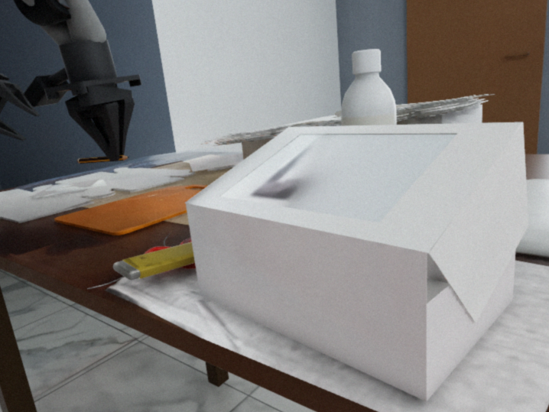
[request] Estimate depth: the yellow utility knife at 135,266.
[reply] approximately 31.7cm
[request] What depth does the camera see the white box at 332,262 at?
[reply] approximately 20.6cm
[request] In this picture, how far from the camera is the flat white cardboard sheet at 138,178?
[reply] approximately 87.0cm
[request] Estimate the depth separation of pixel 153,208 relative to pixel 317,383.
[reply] approximately 39.3cm
